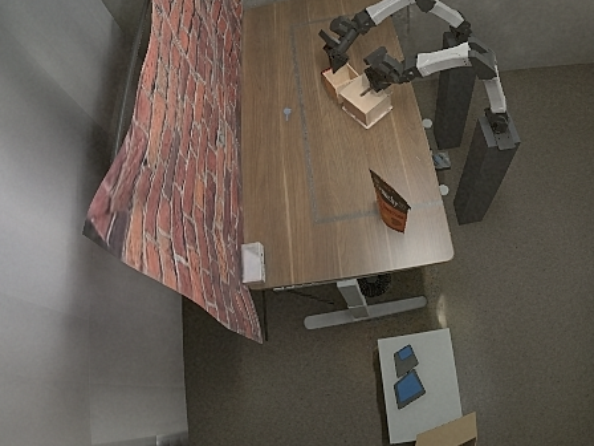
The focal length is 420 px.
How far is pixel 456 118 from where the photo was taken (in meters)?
2.138

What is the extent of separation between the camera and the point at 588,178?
2158mm

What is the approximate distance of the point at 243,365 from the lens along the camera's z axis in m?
2.241

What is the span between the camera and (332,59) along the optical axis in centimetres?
156.4

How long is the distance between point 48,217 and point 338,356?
155.3cm

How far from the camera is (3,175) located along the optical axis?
119.7 cm

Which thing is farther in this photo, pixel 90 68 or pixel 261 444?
pixel 261 444

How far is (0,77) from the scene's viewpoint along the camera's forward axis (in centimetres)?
118.2

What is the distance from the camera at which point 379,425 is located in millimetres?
1975

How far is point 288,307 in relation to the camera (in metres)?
2.308

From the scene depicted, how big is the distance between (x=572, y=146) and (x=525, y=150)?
34.1 cm

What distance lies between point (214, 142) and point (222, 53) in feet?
1.657

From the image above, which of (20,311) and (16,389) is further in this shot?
(20,311)

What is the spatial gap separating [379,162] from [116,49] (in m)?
1.544

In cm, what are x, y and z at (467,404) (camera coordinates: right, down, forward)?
(85.9, 94.6, 191.1)

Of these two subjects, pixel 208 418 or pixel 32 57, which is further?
pixel 208 418

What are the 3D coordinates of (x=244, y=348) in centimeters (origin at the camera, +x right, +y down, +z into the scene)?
(-29.7, 70.0, 227.5)
